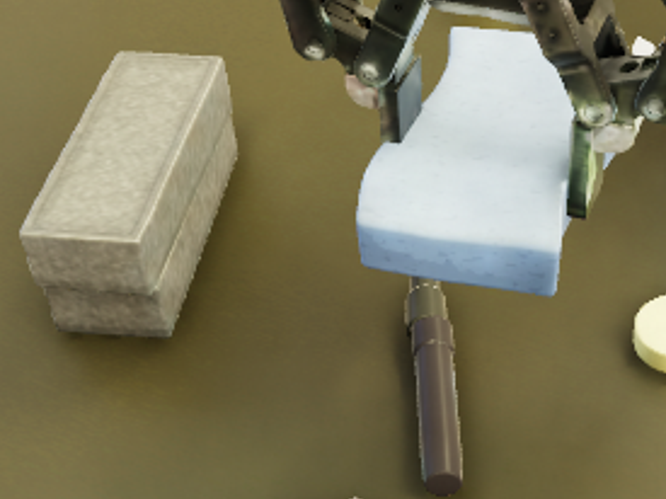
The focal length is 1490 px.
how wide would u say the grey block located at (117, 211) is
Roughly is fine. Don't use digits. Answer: six centimetres
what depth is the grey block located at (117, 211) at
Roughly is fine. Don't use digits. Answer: fifty-nine centimetres
